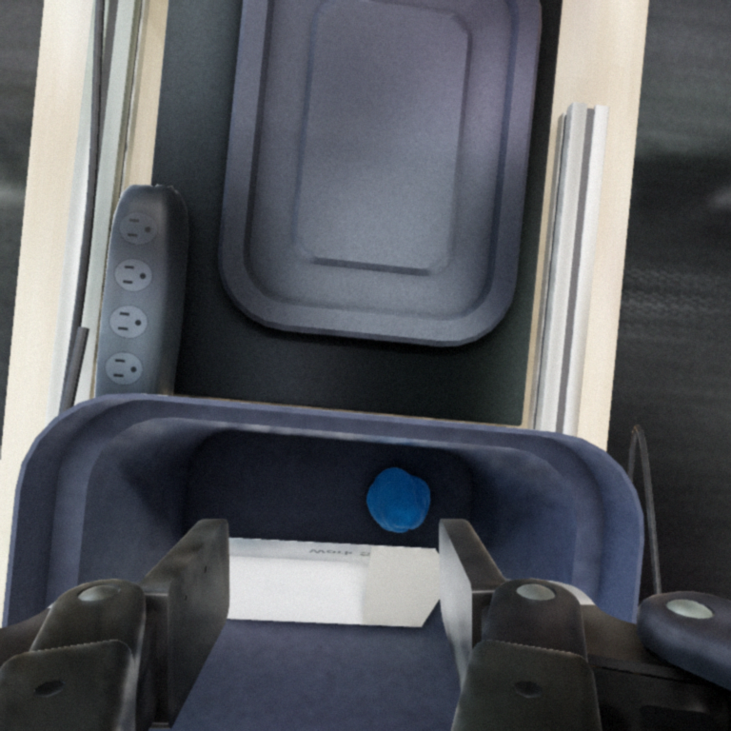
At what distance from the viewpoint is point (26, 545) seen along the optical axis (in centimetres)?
33.3

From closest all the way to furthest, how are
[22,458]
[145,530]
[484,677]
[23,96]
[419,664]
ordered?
[484,677], [145,530], [419,664], [22,458], [23,96]

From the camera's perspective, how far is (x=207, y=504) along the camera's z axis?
1.826 ft

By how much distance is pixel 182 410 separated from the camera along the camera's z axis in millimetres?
367

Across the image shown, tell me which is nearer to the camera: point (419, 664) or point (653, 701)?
point (653, 701)

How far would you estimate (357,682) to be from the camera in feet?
1.577

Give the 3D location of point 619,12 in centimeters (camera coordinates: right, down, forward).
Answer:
(26.6, -37.0, 58.6)

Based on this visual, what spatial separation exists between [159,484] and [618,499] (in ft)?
1.195

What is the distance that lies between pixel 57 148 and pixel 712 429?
1.452m

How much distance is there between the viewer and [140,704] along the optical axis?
0.077 meters

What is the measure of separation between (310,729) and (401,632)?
15.2 cm

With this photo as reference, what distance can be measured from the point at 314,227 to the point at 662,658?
0.498m

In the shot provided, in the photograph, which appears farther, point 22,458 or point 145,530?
point 22,458

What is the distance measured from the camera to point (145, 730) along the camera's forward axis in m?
0.079

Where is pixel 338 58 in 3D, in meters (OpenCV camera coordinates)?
(-0.026, -0.292, 0.531)

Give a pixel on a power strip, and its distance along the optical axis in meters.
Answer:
(156, 306), 0.477 meters

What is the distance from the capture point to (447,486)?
0.572m

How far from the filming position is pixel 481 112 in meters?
0.546
